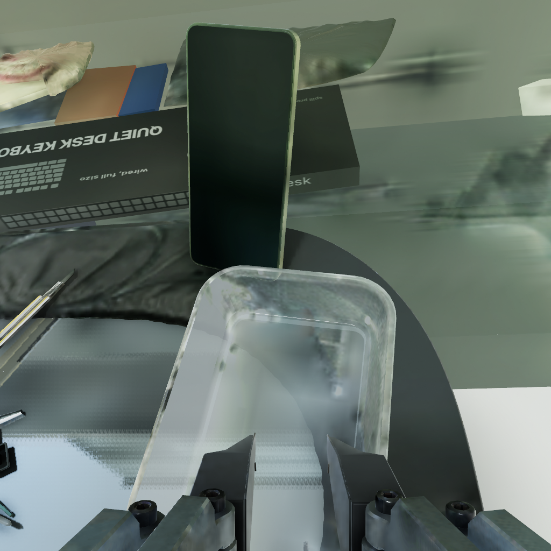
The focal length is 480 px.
> What's the depth to the yellow grey utility knife at x=17, y=323? Report lengths in meters. A rough figure will do. Format: JSON
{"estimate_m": 0.35}
> In this image, is the phone at x=246, y=227 over 0.67 m away from the camera? Format: JSON
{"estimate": false}
> Distance from the surface at x=99, y=545 to the yellow grey utility knife at x=17, y=323? Report lengths in meters. A rough figure will do. Format: JSON
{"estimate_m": 0.32}
> Give me the range from the camera to the surface at x=218, y=139. Report lengths in meters. A rough figure will do. Format: JSON
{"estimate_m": 0.31}
> What's the camera's distance to the surface at x=255, y=253? Report lengths in meters. A rough figure will do. Format: JSON
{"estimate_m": 0.34}
> Find the distance between the surface at x=217, y=528 and the camera. Report lengths in meters. A rough figure will do. Format: JSON
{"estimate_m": 0.09}
> Straight-line distance, the surface at x=218, y=139 to the phone at x=246, y=227? Report lengths in meters. A rough figure will do. Format: JSON
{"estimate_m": 0.06}
